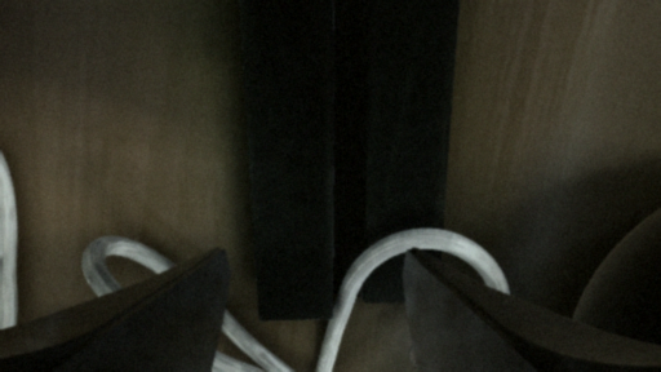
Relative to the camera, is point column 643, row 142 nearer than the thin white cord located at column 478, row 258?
no

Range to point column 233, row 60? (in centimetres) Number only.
15.6

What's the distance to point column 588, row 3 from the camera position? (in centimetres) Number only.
15.5

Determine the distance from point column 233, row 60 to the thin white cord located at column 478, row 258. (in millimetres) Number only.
97

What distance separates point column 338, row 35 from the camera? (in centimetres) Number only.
15.2

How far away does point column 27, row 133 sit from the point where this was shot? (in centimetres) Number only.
16.1

